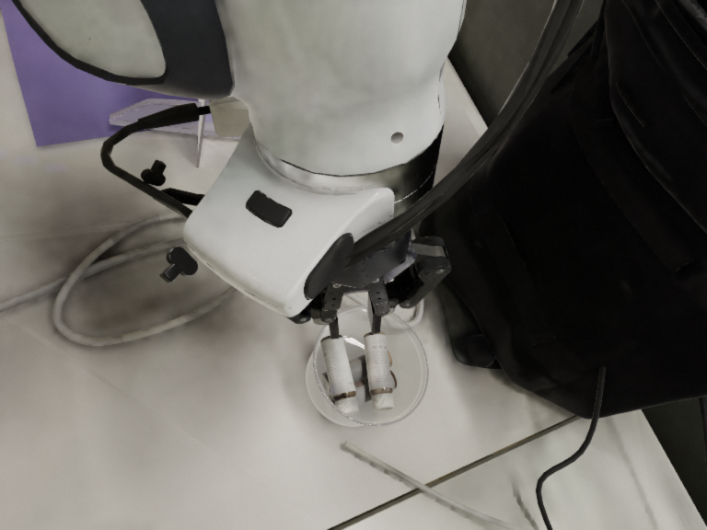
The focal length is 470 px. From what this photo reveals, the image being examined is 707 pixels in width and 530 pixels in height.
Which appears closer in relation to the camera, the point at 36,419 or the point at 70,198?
the point at 36,419

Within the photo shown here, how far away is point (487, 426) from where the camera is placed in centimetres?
52.8

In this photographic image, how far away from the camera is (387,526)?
45.2 cm

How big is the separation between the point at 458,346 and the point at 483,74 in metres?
0.51

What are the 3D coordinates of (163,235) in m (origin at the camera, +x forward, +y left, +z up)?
(0.518, 0.212, 0.033)

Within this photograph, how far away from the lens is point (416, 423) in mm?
506

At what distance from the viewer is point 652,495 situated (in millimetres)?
550

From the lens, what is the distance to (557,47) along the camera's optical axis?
17.0 cm

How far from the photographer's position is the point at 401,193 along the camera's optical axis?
0.671 ft

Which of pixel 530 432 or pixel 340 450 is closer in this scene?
pixel 340 450

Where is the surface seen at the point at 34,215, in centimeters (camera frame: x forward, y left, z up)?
(48.7, 33.4, 5.2)

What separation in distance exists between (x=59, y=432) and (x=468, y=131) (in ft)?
2.17

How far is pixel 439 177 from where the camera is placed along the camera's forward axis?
678mm

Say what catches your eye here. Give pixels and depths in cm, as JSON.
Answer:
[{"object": "small bottle", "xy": [376, 375], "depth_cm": 46.8}, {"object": "light grey cable", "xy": [90, 270], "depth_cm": 46.8}]

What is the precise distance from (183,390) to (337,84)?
0.39m

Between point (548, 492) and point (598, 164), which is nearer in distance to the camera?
point (598, 164)

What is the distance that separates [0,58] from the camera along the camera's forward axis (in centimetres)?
55.8
